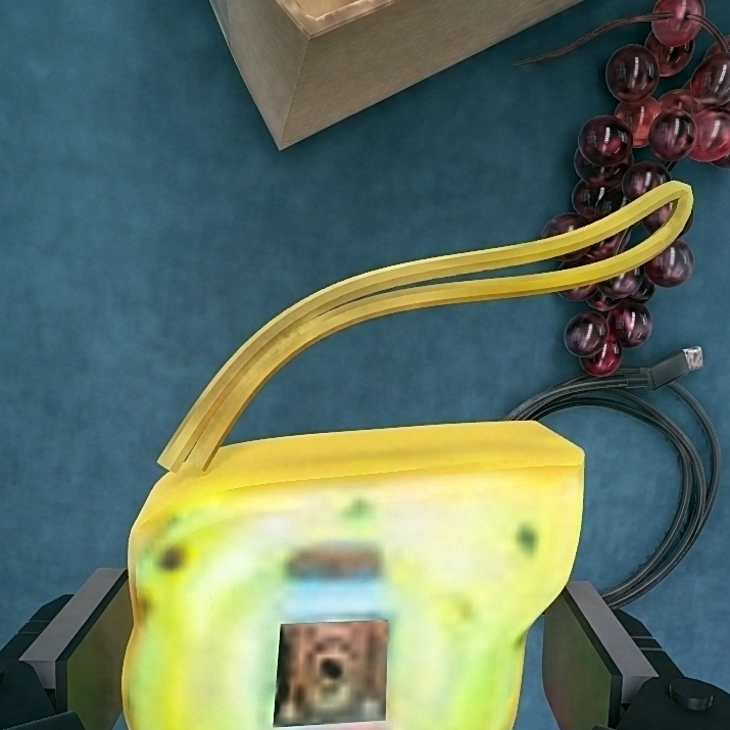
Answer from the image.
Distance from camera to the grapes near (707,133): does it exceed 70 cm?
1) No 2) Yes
1
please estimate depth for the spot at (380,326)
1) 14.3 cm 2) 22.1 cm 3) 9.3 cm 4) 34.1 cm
4
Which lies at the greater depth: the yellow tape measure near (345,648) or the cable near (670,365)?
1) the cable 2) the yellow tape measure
1
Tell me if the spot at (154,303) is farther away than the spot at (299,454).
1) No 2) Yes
2
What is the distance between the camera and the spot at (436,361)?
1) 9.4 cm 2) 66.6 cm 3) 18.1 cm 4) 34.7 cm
4
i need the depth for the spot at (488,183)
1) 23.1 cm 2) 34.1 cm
2
